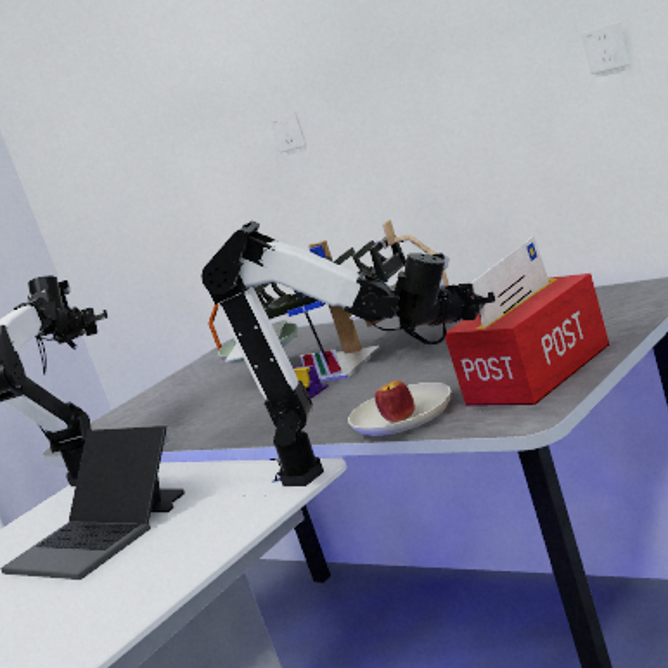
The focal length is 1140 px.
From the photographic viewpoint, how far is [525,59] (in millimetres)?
2441

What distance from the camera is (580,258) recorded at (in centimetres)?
254.2

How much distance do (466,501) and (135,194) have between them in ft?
4.17

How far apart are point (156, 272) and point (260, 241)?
1.55 metres

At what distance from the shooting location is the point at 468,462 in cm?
294.5

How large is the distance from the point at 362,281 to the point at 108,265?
5.843ft

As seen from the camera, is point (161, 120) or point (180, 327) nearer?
point (161, 120)

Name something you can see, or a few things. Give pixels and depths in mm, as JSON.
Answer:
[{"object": "envelope", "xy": [516, 288], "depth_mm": 2061}, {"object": "laptop", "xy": [106, 525], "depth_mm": 2007}, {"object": "cream plate", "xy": [433, 393], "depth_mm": 2154}, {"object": "stand", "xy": [348, 340], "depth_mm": 2609}, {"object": "post box", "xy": [570, 341], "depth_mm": 2042}]

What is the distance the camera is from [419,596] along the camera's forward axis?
302.7cm

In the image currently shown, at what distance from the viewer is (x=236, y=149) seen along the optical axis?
9.804ft

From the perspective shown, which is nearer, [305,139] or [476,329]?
[476,329]

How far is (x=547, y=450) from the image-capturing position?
195.0cm

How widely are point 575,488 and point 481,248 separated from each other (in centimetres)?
63.4

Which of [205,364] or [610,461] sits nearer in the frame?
[610,461]

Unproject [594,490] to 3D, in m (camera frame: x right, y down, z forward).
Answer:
(0.626, 0.378, 2.754)

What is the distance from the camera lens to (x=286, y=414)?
1899mm

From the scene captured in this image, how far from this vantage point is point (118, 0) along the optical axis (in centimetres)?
302.4

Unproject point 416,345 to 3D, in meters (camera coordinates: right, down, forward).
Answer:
(0.182, 0.026, 2.546)
